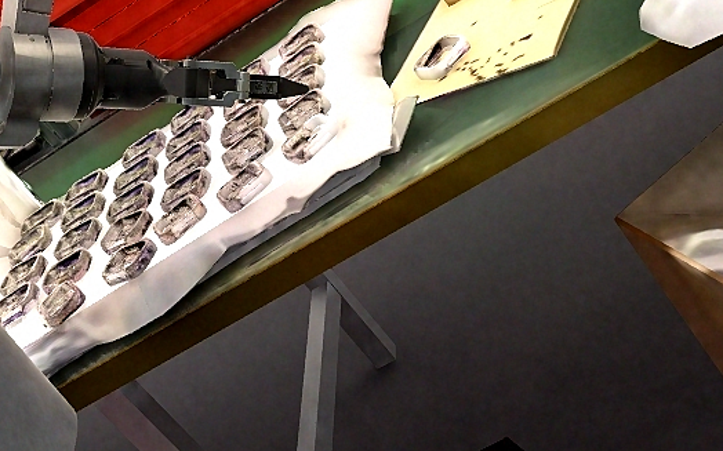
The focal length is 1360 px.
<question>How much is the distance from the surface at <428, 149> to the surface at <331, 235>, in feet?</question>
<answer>In the real scene, the surface at <428, 149> and the surface at <331, 235> are separated by 0.3 ft, point to point.</answer>
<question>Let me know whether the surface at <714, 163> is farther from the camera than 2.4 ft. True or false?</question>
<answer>True.</answer>
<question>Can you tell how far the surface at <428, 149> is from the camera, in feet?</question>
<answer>Measured from the camera, the surface at <428, 149> is 3.7 ft away.</answer>
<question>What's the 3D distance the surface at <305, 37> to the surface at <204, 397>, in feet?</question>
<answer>The distance separating the surface at <305, 37> and the surface at <204, 397> is roughly 4.7 ft.</answer>
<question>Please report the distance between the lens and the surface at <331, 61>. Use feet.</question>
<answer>The distance between the lens and the surface at <331, 61> is 4.2 ft.</answer>
